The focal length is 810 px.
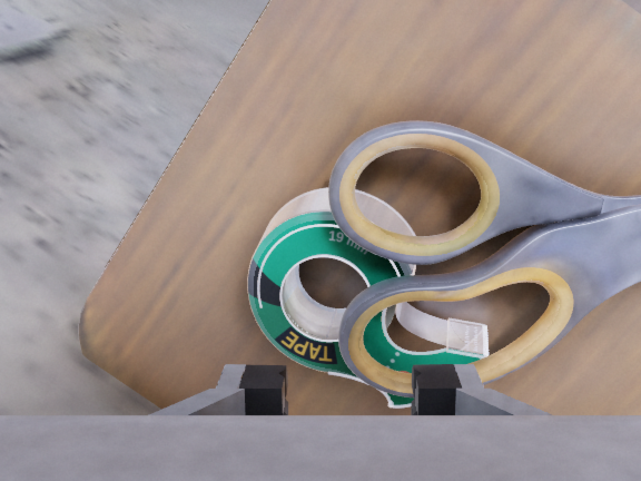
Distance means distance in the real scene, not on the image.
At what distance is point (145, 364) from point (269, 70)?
0.395 feet

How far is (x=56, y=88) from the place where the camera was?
1.538ft

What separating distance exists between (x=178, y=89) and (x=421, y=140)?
387 millimetres

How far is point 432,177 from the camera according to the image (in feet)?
0.851

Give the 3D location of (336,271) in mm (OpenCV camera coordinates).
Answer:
(6, 10, 276)

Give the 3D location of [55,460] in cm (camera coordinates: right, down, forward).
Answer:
(-4.1, 3.4, 12.5)

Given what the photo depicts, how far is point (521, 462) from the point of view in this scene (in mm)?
123

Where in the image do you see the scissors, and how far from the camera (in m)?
(625, 236), 0.229 m

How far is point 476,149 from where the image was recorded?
0.226 meters

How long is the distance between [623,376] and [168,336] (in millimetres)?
161

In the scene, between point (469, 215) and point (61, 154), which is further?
point (61, 154)

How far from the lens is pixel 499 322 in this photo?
0.272 meters

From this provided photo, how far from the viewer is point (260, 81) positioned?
25.9 centimetres

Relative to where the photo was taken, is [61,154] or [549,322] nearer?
[549,322]

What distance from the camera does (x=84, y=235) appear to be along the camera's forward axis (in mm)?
368

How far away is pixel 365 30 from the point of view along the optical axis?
24.8 centimetres

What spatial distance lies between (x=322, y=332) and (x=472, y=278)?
0.057m
